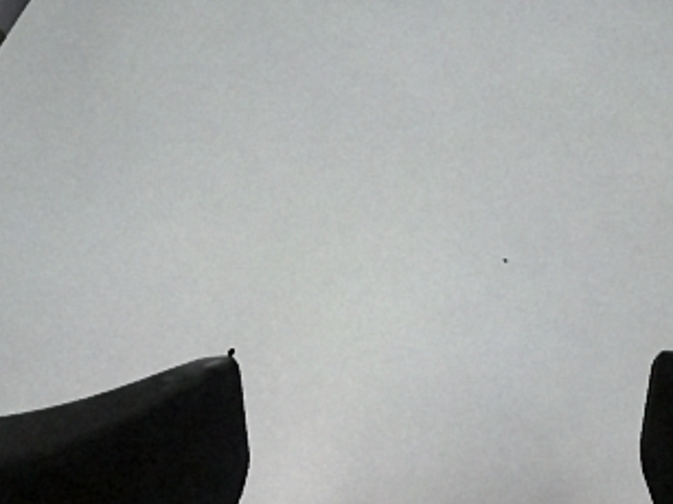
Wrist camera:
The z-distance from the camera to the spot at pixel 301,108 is 0.323 meters.
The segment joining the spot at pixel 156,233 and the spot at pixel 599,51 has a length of 0.270 meters.
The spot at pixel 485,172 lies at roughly 0.299 meters from the camera.
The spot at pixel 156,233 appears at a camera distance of 0.306 meters.
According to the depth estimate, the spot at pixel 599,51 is 0.319 meters from the camera.
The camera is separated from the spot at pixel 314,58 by 0.334 meters.
